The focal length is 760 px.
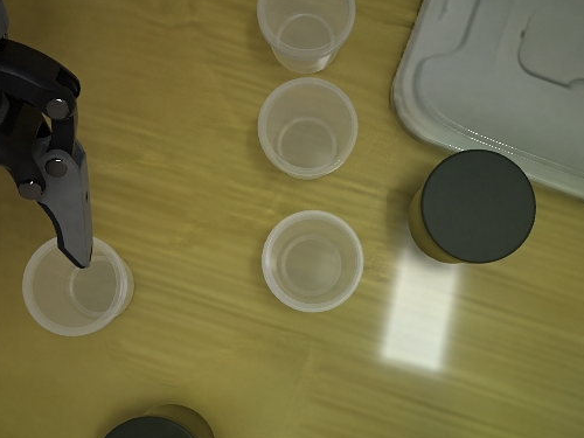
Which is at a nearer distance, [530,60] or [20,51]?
[20,51]

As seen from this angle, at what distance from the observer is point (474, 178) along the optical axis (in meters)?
0.411

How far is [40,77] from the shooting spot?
25.9 centimetres

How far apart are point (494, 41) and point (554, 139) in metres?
0.073

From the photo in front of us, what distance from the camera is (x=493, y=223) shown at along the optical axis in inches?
16.09

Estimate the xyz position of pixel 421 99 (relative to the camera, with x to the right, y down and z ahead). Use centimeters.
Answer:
(8.2, -7.5, 48.1)

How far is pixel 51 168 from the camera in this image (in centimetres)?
27.7

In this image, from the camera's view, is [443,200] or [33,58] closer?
[33,58]

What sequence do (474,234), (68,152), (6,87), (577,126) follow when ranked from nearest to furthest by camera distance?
(6,87), (68,152), (474,234), (577,126)

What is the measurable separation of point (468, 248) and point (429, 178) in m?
0.043

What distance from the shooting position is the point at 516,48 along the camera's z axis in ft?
1.579

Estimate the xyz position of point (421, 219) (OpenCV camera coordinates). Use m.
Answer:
(0.070, 0.000, 0.414)

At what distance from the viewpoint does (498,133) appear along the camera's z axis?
0.476 m

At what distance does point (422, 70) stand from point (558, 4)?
0.098 metres

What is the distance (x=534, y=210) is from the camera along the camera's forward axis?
0.409 m

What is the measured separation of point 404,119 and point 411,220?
65 millimetres

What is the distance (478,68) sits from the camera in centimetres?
48.1
